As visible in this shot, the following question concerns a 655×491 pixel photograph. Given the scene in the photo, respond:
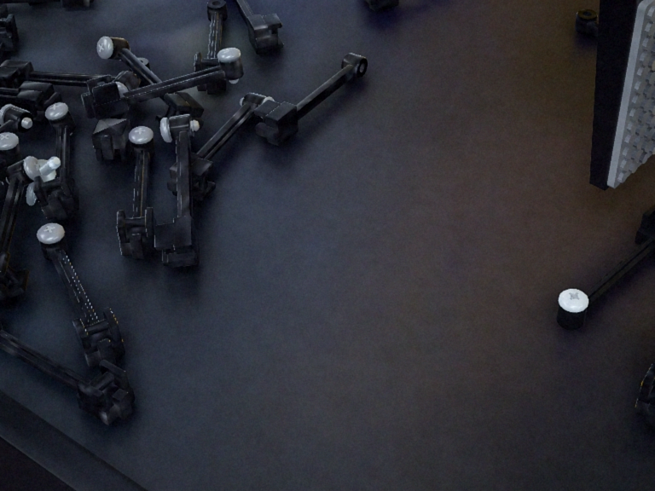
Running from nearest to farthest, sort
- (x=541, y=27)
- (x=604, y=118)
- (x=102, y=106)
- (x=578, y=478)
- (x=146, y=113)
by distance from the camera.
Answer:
(x=578, y=478) → (x=604, y=118) → (x=102, y=106) → (x=146, y=113) → (x=541, y=27)

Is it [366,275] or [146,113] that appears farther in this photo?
[146,113]

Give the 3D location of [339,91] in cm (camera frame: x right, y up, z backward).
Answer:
(0.4, 4.9, -36.2)

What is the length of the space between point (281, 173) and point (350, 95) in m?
0.044

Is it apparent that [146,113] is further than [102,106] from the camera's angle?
Yes

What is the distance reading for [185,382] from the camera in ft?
0.897

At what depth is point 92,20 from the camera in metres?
0.400

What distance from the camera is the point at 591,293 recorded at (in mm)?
284

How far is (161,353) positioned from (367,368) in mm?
51

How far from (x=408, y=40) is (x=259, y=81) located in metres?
0.054

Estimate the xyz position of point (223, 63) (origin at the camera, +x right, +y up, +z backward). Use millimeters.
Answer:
(-32, 56, -348)

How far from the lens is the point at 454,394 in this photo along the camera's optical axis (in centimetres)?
26.8

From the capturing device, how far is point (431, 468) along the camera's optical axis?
25.2cm

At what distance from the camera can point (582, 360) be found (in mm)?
274

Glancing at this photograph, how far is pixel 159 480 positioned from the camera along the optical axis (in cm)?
25.2

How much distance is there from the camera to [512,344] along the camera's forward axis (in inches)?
10.98

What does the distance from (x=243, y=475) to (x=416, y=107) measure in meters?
0.146
